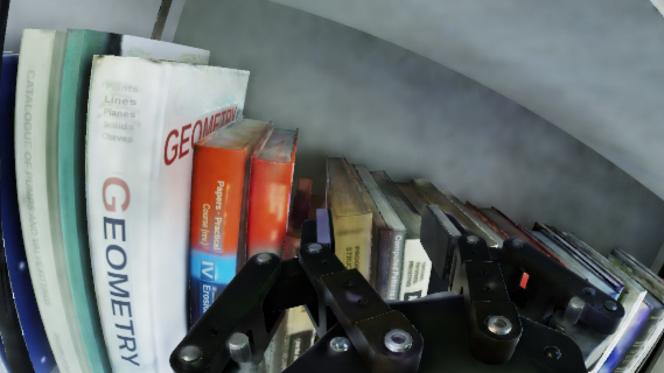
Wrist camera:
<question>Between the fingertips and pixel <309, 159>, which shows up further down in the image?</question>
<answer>The fingertips</answer>
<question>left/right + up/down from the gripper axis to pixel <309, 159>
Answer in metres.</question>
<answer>Left 0.035 m; down 0.023 m</answer>
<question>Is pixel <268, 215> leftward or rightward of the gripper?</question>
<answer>Left</answer>
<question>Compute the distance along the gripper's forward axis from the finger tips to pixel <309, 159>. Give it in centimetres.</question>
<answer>22.1 cm</answer>
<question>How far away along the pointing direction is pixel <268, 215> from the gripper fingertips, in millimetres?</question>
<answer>45 mm</answer>
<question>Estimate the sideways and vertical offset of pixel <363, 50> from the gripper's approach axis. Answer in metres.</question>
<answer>Right 0.025 m; up 0.102 m</answer>
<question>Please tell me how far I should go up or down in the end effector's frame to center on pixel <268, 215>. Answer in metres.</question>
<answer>Down 0.015 m</answer>
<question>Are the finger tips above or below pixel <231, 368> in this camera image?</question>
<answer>Above</answer>
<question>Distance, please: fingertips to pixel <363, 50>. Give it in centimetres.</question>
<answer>24.4 cm</answer>
